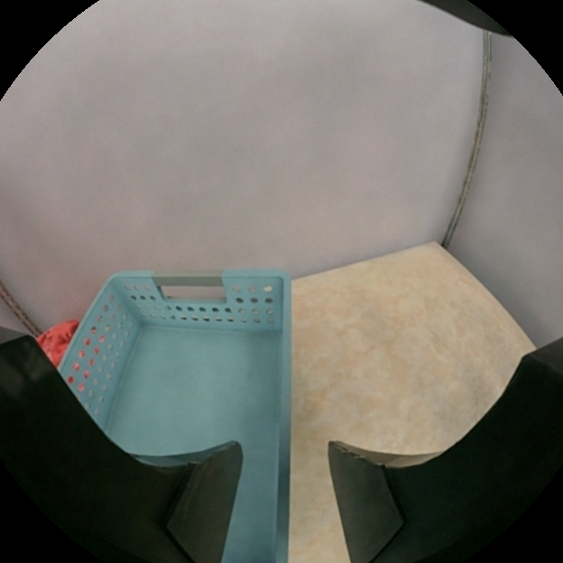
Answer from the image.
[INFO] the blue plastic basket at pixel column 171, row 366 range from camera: 225 millimeters
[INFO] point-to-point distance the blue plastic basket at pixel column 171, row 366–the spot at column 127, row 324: 78 millimeters
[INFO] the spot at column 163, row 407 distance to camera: 190 millimeters
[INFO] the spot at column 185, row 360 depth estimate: 232 millimeters
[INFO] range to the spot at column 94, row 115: 183 millimeters
